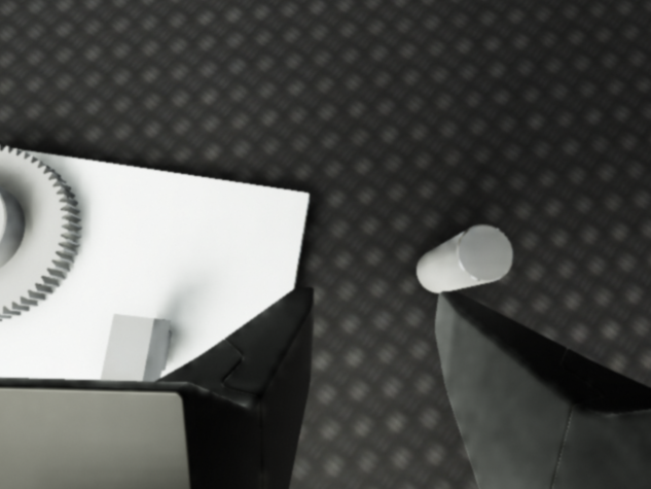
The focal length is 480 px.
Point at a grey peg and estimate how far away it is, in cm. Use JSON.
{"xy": [441, 267], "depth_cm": 14.8}
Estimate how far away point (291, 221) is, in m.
0.177
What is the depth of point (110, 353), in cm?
14.1
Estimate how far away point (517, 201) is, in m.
0.187
